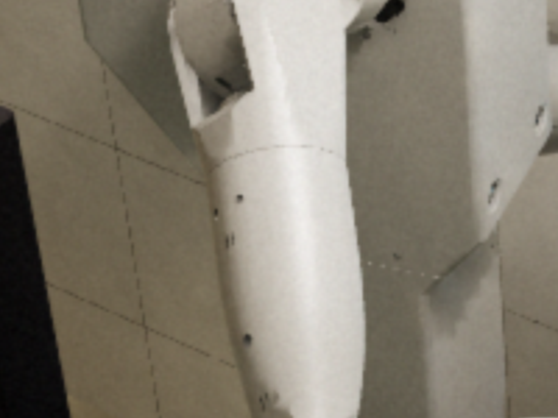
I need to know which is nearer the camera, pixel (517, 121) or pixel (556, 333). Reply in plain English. Pixel (517, 121) is closer.
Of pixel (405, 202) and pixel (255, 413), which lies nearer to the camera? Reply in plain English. Going with pixel (255, 413).
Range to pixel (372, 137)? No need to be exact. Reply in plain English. Somewhere near 9 ft.
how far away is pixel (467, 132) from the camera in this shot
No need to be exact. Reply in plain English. It's 9 ft away.
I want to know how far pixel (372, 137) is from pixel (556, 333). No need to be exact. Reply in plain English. About 3 ft.
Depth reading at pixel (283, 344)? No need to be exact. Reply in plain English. About 8 ft from the camera.
